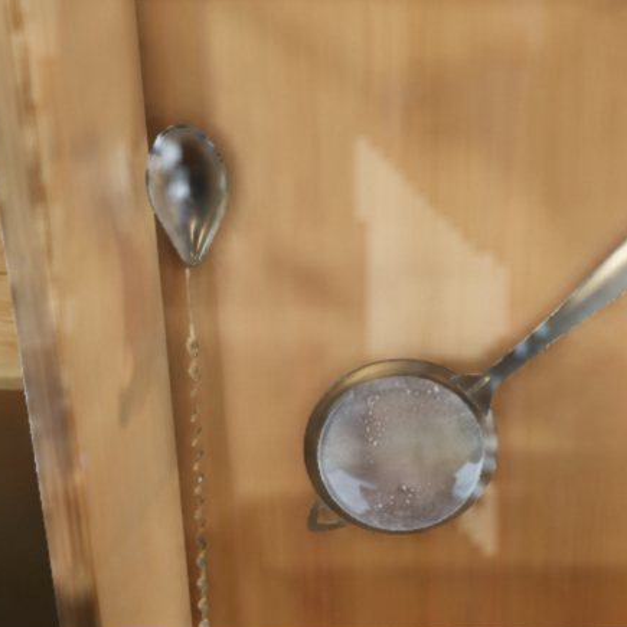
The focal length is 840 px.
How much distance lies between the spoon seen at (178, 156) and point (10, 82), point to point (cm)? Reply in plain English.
The actual distance between the spoon seen at (178, 156) and point (10, 82) is close to 8.3 cm.
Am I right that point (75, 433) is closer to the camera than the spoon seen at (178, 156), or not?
yes
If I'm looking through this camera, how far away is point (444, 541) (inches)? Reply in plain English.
Point (444, 541) lies at roughly 13.4 in from the camera.
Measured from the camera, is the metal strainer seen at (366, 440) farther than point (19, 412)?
no
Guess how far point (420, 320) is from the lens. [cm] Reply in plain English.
Along the camera's viewing axis, point (420, 320) is 32.0 cm out.
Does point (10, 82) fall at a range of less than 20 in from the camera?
yes
